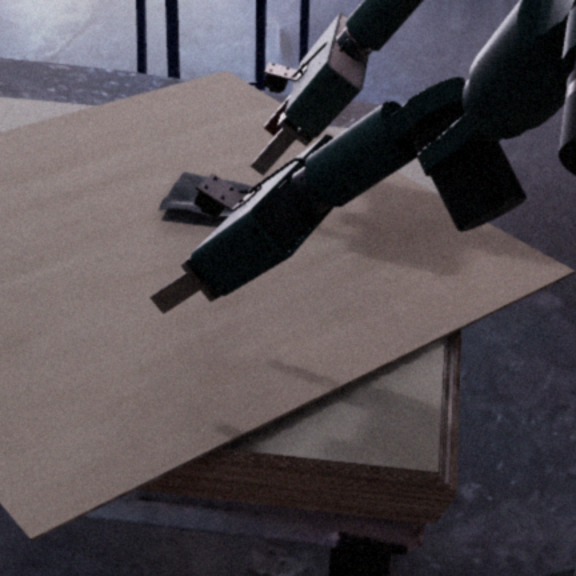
distance camera the plywood sheet seen at 358,426
A) 50 cm
B) 99 cm
C) 70 cm
-> B)
which is deeper the point at 35,75 or the point at 528,484
A) the point at 528,484
B) the point at 35,75
-> A)
The point at 396,288 is how far from the camera?
A) 714 cm
B) 115 cm
C) 389 cm
D) 212 cm
-> B)
